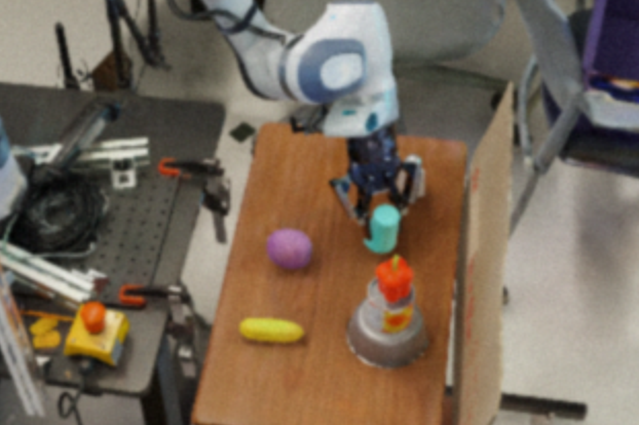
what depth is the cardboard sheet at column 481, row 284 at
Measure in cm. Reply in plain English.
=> 175 cm from the camera.
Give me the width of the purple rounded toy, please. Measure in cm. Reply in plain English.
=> That'd be about 7 cm.
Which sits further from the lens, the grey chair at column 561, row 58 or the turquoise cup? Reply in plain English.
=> It's the grey chair.
